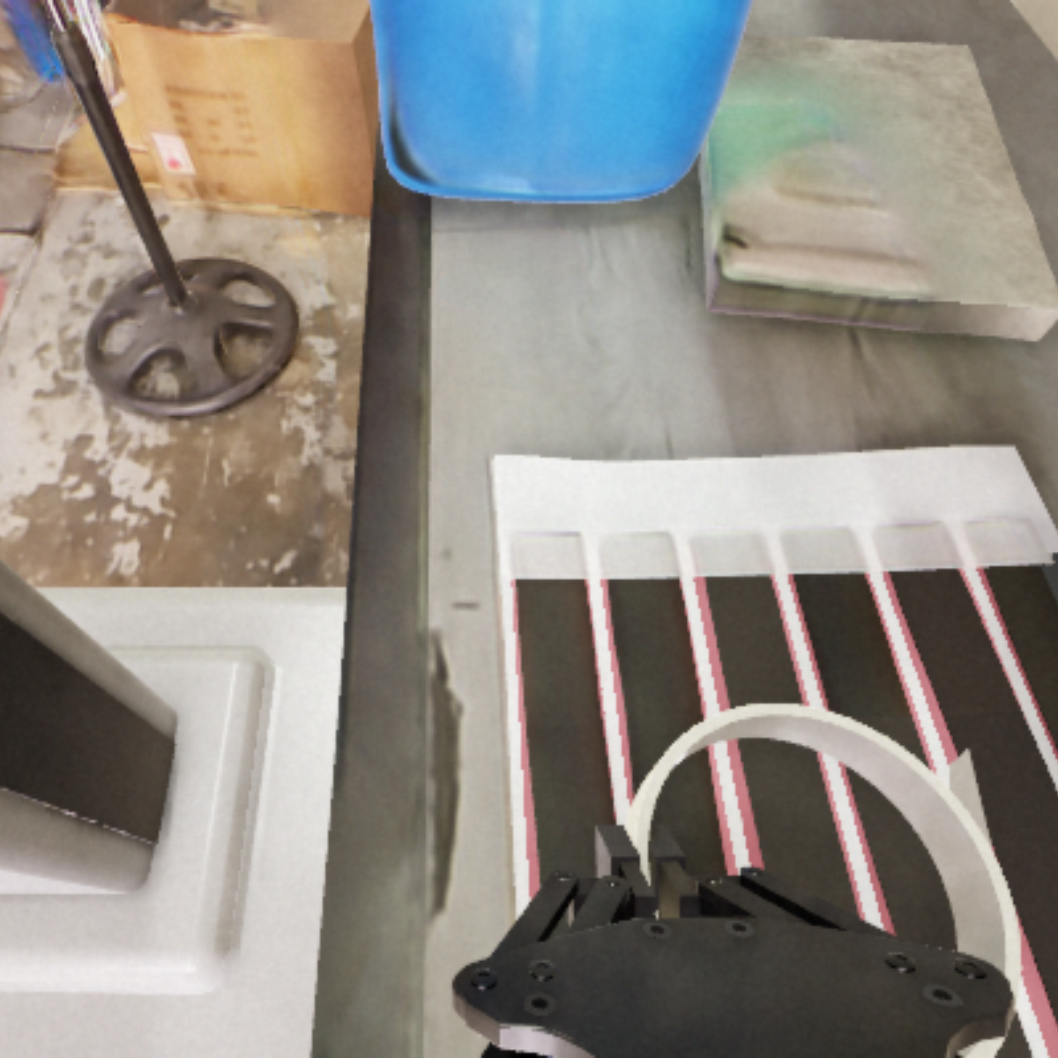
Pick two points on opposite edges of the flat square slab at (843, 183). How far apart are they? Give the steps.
Actual span ≈ 15.5 cm
Opposite edges: (698, 175), (1023, 194)
Span in the image = √((1023 - 698)² + (194 - 175)²) = 326 px
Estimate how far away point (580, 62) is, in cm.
31.8
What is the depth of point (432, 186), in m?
0.381
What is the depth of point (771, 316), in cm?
34.7
